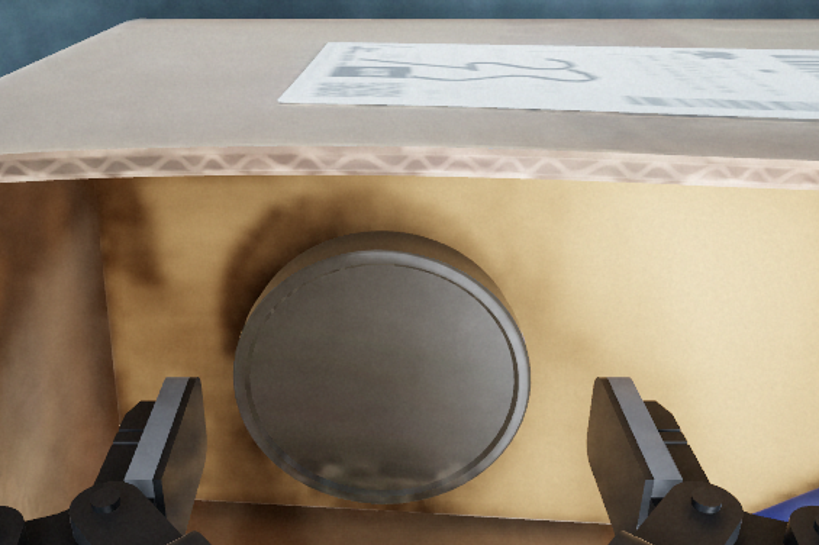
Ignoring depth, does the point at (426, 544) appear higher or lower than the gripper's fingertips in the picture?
lower
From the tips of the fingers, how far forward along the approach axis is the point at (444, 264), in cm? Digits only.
1.0
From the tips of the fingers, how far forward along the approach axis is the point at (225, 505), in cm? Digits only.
3.0
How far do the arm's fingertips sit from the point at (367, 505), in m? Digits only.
0.058
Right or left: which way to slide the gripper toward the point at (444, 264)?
right
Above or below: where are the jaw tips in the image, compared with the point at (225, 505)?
above
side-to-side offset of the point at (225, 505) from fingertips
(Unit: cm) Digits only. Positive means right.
-4.8
